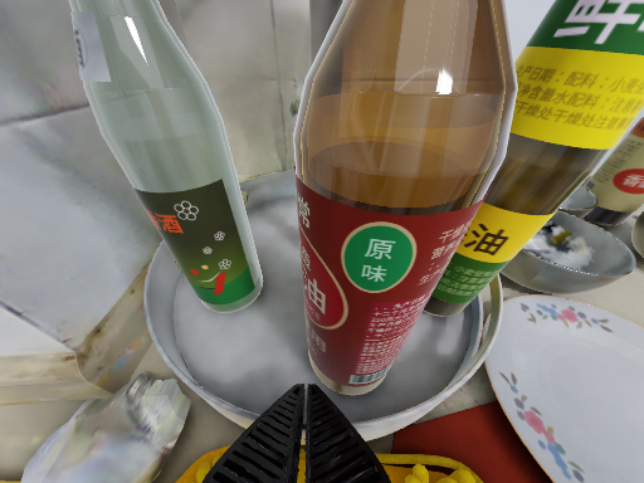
- Depth estimate for the green label liquor bottle at (159, 130), please. Use centimeters.
- 9.9 centimetres.
- Depth estimate for the surface at (5, 110), please. Use centimeters.
- 11.2 centimetres.
- Depth estimate for the surface at (632, 308), please. Use centimeters.
- 22.1 centimetres.
- Depth estimate for the surface at (268, 171), please. Use centimeters.
- 34.9 centimetres.
- How far must I translate sideways so my jaws align with the surface at (5, 110)? Use centimeters.
- Left: 15.0 centimetres.
- up or down in the cam view to aim at the green label liquor bottle at (159, 130)
- Up.
